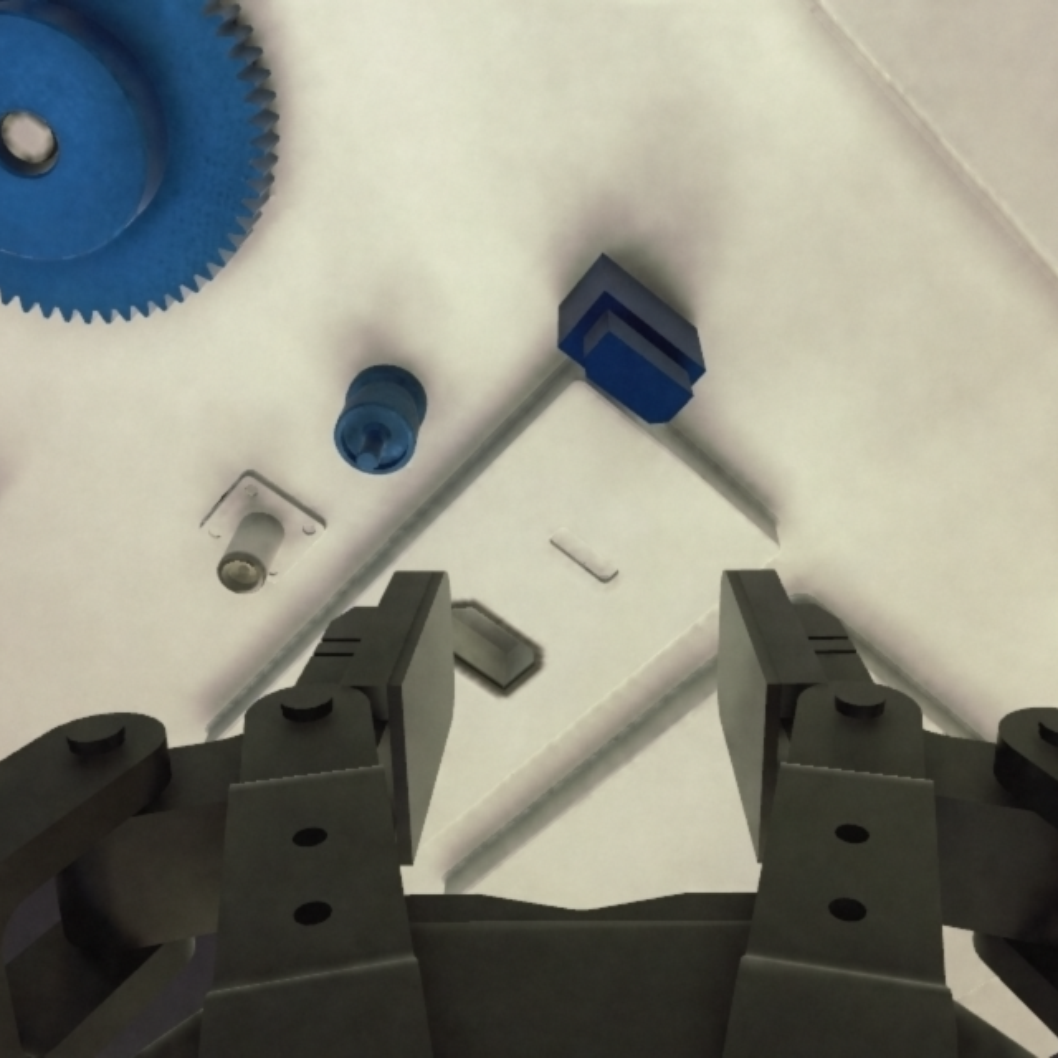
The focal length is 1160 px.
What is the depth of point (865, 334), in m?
0.197
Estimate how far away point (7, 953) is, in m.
0.292
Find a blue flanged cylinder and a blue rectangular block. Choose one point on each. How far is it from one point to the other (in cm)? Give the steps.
Blue flanged cylinder: pixel (361, 435), depth: about 19.2 cm
Blue rectangular block: pixel (624, 344), depth: about 17.1 cm
Offset across the image: about 4.5 cm
Depth offset = 19.2 - 17.1 = 2.1 cm
Straight-line distance = sqrt(offset across the image^2 + depth offset^2) = sqrt(4.5^2 + 2.1^2) = 5.0 cm
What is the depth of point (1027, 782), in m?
0.105
